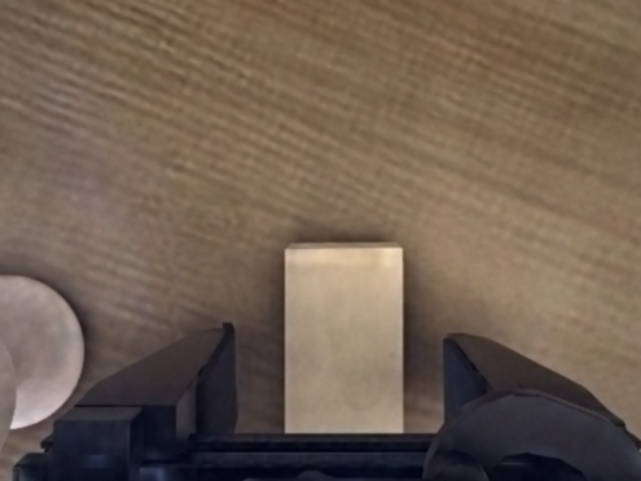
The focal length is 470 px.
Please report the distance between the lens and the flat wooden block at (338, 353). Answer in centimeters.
12.1 centimeters
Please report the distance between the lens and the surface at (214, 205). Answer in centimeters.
13.3 centimeters
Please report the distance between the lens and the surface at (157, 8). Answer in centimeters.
12.8 centimeters
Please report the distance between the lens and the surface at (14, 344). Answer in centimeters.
12.6 centimeters
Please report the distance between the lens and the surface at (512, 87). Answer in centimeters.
12.7 centimeters
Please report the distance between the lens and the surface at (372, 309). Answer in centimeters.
11.9 centimeters
